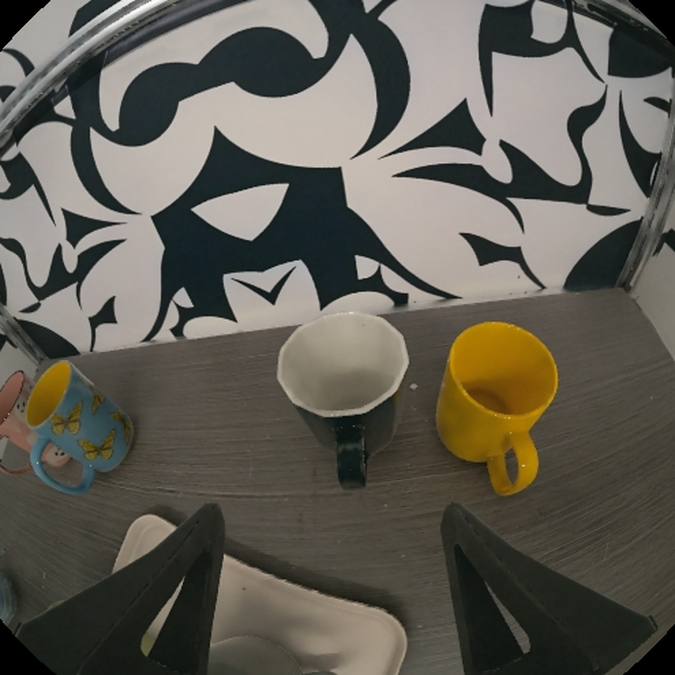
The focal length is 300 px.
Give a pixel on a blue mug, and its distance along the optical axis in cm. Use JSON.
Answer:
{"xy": [85, 419], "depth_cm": 22.5}

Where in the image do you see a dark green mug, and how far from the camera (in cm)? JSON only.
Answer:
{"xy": [341, 405], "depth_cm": 28.6}

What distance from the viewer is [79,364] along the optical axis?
1.319 feet

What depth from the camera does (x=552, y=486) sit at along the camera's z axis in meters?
0.20

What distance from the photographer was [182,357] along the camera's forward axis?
375mm

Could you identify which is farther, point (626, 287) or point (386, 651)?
point (626, 287)

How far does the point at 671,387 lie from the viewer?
0.703ft

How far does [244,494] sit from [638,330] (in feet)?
1.75

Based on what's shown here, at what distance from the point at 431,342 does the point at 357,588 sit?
259 mm

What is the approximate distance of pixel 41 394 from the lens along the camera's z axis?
0.740ft

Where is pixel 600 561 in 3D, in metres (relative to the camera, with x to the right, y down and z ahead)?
(0.228, 0.195, 0.140)

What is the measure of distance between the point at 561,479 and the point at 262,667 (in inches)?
11.05

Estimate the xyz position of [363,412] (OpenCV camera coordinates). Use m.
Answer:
(0.014, 0.042, 0.165)

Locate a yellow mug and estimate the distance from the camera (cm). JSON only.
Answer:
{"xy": [498, 392], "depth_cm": 25.9}

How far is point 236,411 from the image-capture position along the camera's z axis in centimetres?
30.9

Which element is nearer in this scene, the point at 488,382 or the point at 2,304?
the point at 488,382

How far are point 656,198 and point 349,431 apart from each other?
54.3 cm

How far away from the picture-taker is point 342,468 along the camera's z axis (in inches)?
6.21

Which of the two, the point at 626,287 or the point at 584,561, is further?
the point at 626,287

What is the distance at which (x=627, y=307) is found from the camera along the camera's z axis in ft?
1.01
